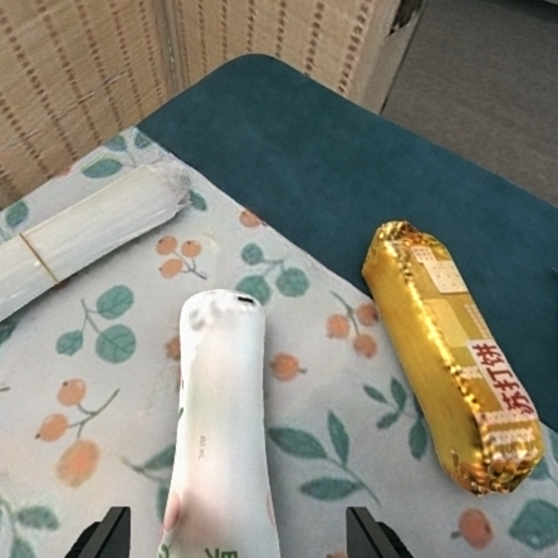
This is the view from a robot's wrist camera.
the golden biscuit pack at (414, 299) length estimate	20.0 centimeters
